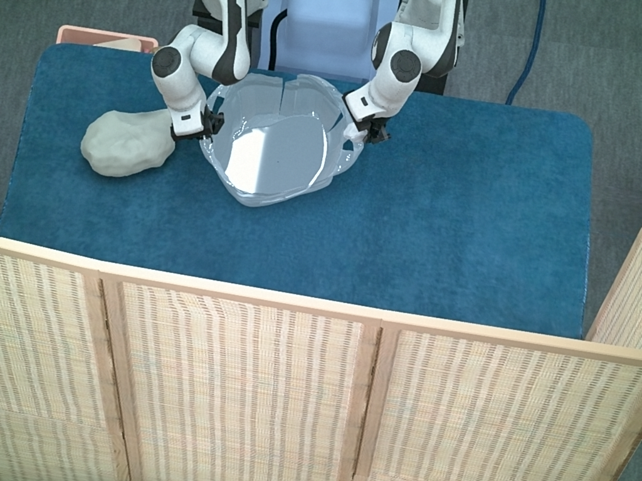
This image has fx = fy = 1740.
- Measure the straight-line distance from the spot at (601, 196) to the spot at (135, 164). Give it in m. No need to be exact.
= 1.5
- Along the camera's viewing axis, how much farther is the spot at (19, 51) than the spot at (135, 164) (m)? No need to be exact.
= 1.0
- For the log: distance between the spot at (596, 99) and the spot at (234, 220) (m)? No need to be exact.
= 1.5
- In this photo, does the spot at (596, 99) lie less than 2 metres from the point the shot was taken from?
= No.
- Is the spot at (601, 196) or the spot at (234, 220) the nearer one?
= spot at (234, 220)
- Tell me how far into the scene the spot at (418, 146) sits, measured from the camera. Give it in m. No need to be exact.
= 4.2
